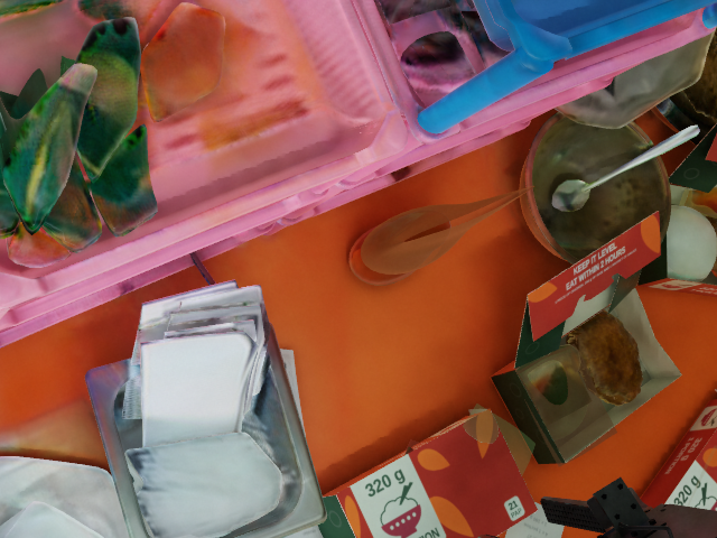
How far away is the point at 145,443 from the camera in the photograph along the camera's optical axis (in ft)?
2.95

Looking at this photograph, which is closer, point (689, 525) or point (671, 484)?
point (689, 525)

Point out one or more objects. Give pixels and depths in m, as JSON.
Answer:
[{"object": "steel spoon", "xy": [574, 195], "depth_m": 1.171}, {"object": "meal box", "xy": [616, 295], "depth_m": 1.112}]

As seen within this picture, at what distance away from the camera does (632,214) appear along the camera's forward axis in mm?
1192

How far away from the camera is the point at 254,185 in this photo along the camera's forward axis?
0.72m

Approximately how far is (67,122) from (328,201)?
1.349 ft

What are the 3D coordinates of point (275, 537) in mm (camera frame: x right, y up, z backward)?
(-68, -218, -893)

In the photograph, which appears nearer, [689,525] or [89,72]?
[89,72]

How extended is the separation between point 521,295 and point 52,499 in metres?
0.52

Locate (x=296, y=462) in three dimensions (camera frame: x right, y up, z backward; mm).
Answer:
(-52, -160, -914)

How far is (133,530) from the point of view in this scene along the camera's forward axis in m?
0.85

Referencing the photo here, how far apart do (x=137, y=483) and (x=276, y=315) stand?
21.1 cm

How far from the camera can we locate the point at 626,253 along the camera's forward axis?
1068 millimetres

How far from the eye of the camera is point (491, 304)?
3.726 ft

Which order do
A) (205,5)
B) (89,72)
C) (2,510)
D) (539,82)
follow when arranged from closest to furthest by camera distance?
(89,72), (205,5), (539,82), (2,510)

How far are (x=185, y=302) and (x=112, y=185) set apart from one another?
0.613 feet

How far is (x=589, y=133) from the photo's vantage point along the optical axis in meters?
1.18

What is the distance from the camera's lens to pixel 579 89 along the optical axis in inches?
38.57
